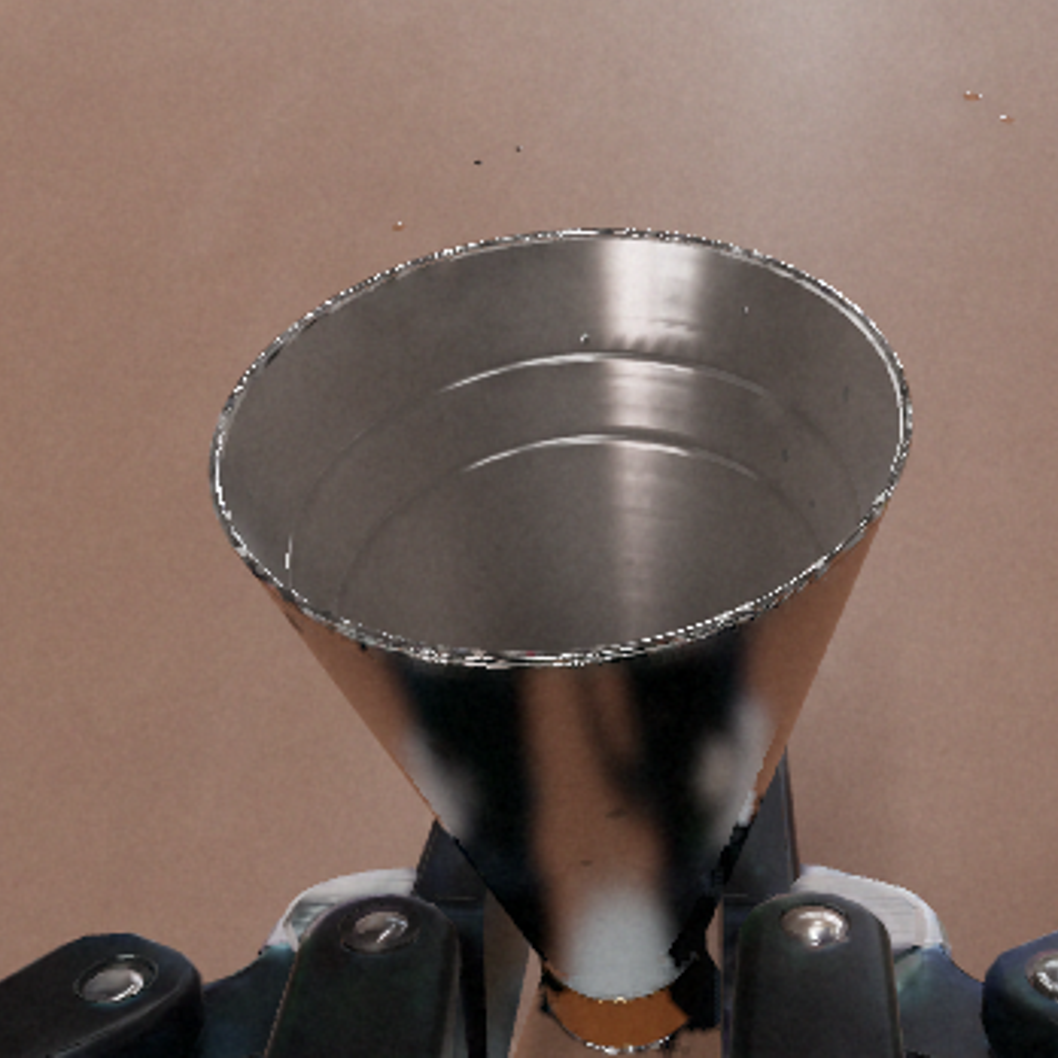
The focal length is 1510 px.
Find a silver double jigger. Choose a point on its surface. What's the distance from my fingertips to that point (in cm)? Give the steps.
Where the fingertips would meet: pixel (637, 824), depth: about 16.1 cm
Silver double jigger: pixel (539, 487), depth: about 12.9 cm
Ahead = object depth - fingertip depth = 12.9 - 16.1 = -3.2 cm
Right of the fingertips: about -0.7 cm
Down from the fingertips: about -3.8 cm
Straight-line distance = sqrt(ahead^2 + right^2 + down^2) = sqrt((-3.2)^2 + (-0.7)^2 + (-3.8)^2) = 5.0 cm
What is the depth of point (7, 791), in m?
0.243
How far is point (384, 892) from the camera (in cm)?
12.6
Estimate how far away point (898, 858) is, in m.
0.235
